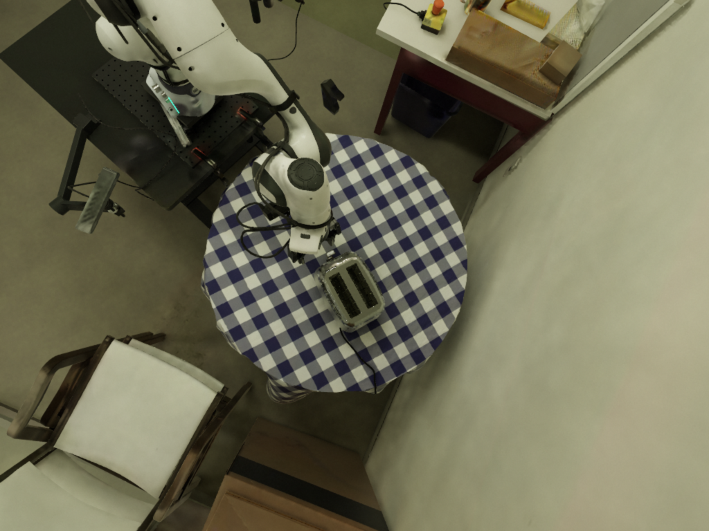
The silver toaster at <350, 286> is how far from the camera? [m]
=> 1.16
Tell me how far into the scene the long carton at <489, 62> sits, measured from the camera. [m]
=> 1.46
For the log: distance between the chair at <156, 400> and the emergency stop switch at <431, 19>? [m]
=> 1.73
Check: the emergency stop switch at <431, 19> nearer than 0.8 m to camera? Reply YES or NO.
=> NO.
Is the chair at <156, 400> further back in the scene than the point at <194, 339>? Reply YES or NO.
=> NO.
